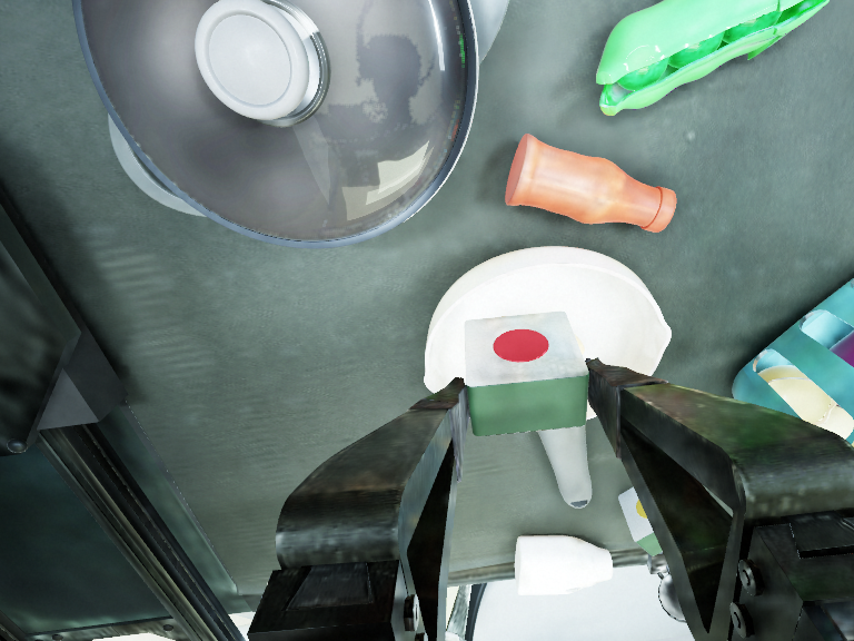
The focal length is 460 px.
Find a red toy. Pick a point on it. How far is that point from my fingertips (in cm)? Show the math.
Where the fingertips would meet: at (524, 376), depth: about 15.3 cm
Red toy: at (534, 165), depth: about 19.1 cm
Forward = object depth - fingertip depth = 19.1 - 15.3 = 3.8 cm
Right of the fingertips: about 0.8 cm
Down from the fingertips: about -8.3 cm
Total distance = sqrt(forward^2 + right^2 + down^2) = sqrt(3.8^2 + 0.8^2 + (-8.3)^2) = 9.2 cm
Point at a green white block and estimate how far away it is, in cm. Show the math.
Pixel: (549, 380)
Edge pixels: (466, 379), (586, 367)
Apparent size = sqrt((586 - 466)^2 + (379 - 367)^2) = 121 px
Physical size: about 3.7 cm
Depth = focal length * physical size / apparent size = 460 * 3.7 / 121 = 14.1 cm
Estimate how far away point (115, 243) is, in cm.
22.8
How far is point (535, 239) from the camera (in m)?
0.236
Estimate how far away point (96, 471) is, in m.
0.276
